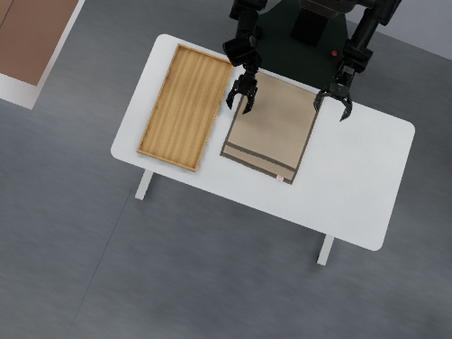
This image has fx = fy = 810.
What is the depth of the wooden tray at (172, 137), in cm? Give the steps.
Physical size ≈ 48.7 cm
Opposite edges: (167, 159), (204, 55)
Size in the image = √((204 − 167)² + (159 − 55)²) = 110 px
Depth = focal length × physical size / size in the image = 810 × 48.7 / 110 = 358.6 cm
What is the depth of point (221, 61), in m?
3.50
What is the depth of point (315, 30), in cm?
391.9
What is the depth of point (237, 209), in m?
4.13
